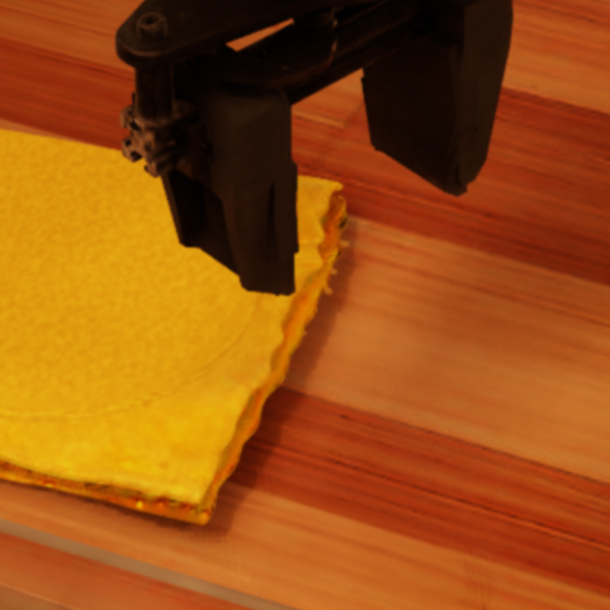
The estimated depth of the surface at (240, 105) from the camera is 21.8 inches.
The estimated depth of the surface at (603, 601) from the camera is 23.2 inches.
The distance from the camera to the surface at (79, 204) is 26.7 inches.
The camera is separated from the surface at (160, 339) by 25.3 inches.
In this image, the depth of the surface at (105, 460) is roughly 24.1 inches.
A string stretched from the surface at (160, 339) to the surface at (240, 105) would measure 3.9 inches.
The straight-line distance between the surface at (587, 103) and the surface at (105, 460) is 6.6 inches.
